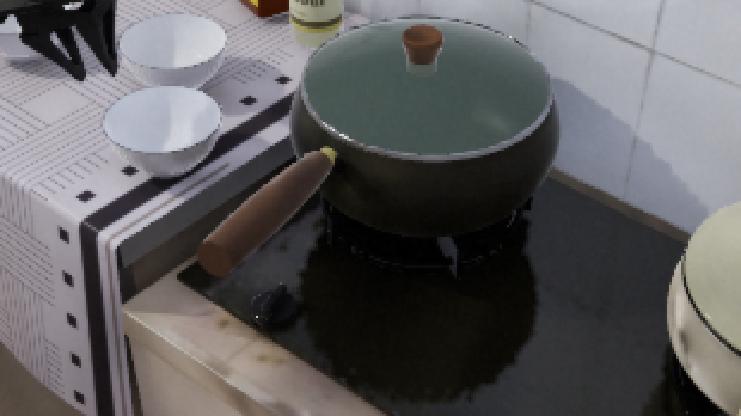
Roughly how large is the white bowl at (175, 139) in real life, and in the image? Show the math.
Physical size ≈ 11.8 cm
Edges: (103, 132), (219, 132)
Size in pixels = 219 − 103 = 116 px
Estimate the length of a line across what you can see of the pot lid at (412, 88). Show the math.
Physical size ≈ 24.8 cm
Edges: (301, 88), (552, 88)
Size in pixels = 552 − 301 = 251 px
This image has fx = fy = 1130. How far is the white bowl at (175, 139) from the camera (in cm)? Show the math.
Distance = focal length × physical size / size in pixels = 1130 × 11.8 / 116 = 114.9 cm
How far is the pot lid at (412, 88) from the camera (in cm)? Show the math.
Distance = focal length × physical size / size in pixels = 1130 × 24.8 / 251 = 111.6 cm
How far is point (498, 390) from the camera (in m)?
1.05
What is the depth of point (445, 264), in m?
1.14
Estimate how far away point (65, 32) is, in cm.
108.7
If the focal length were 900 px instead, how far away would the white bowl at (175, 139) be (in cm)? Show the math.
Distance = focal length × physical size / size in pixels = 900 × 11.8 / 116 = 91.6 cm
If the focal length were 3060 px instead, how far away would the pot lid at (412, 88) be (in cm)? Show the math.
Distance = focal length × physical size / size in pixels = 3060 × 24.8 / 251 = 302.3 cm
